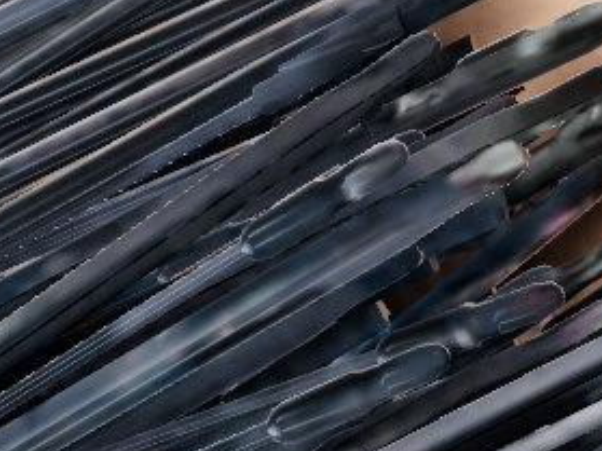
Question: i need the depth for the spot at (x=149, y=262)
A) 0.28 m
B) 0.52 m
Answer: A

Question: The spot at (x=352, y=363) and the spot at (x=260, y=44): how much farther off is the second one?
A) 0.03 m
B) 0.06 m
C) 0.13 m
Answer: B

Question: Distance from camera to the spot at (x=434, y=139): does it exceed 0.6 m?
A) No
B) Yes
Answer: A

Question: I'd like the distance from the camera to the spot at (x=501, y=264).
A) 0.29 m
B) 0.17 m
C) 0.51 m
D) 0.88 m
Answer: A

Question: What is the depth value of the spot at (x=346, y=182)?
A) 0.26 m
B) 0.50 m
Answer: A

